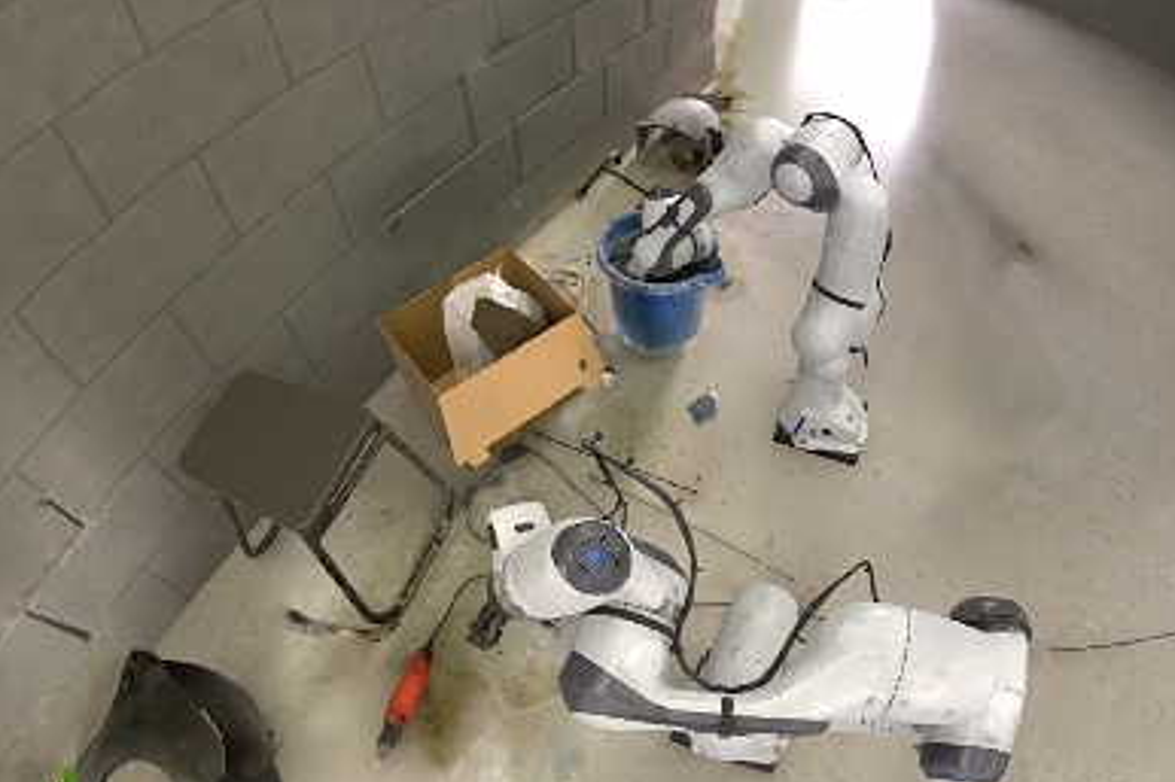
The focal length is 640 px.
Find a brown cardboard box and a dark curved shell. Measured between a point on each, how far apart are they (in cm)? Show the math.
Brown cardboard box: pixel (506, 387), depth ≈ 126.5 cm
Dark curved shell: pixel (238, 762), depth ≈ 89.7 cm
Gap across the image ≈ 78.4 cm
Depth gap = 126.5 - 89.7 = 36.8 cm
Distance = √(gap across the image² + depth gap²) = √(78.4² + 36.8²) = 86.6 cm
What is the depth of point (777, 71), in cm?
245.4
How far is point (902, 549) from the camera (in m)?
1.246
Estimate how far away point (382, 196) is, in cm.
130.1
